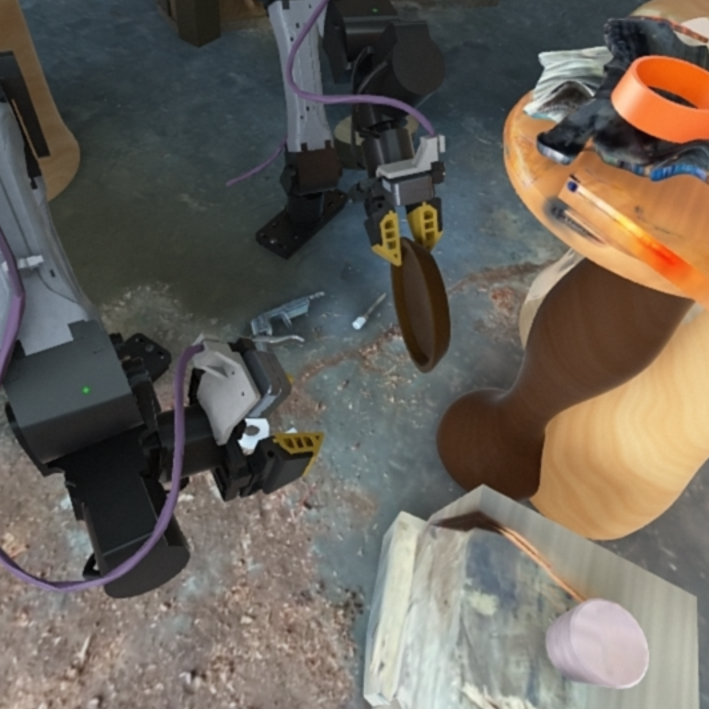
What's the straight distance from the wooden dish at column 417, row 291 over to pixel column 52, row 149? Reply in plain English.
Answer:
28 in
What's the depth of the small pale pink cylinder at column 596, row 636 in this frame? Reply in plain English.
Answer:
It's 16 in away.
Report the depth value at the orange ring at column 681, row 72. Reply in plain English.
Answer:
I'd say 14 in.
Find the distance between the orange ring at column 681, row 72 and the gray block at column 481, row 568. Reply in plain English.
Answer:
16 in
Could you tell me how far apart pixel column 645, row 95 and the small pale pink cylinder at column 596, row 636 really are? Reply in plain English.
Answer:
Roughly 15 in.
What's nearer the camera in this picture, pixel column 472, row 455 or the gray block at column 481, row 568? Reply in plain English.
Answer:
The gray block at column 481, row 568 is closer.
